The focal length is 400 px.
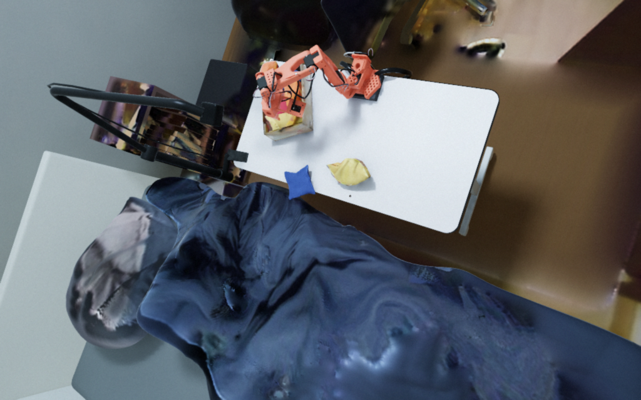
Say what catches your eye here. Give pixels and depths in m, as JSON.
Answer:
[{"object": "yellow bag", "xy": [358, 172], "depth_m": 1.114}, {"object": "blue bag", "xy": [302, 177], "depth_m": 1.238}]

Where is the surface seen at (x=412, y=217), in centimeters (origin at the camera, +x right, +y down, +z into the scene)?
(25.3, 4.7, 109.1)

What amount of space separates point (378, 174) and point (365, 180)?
0.04 meters

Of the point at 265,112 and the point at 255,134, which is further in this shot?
the point at 255,134

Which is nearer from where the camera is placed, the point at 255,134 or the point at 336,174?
the point at 336,174

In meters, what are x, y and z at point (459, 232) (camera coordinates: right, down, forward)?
(0.528, 0.125, 1.517)

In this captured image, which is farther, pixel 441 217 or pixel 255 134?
pixel 255 134

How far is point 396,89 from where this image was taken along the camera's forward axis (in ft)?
3.84

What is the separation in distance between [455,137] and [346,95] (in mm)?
333

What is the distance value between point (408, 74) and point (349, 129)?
0.771 feet

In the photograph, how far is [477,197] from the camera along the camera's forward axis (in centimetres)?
151.2

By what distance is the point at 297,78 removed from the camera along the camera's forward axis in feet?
3.35

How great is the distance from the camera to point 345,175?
3.766ft

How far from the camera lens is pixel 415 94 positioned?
3.741 feet

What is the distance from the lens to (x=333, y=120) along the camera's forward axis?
1.25 meters

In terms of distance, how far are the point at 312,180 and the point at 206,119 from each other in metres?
0.55

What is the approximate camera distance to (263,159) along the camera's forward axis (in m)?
1.35

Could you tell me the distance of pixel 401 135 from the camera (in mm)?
1141
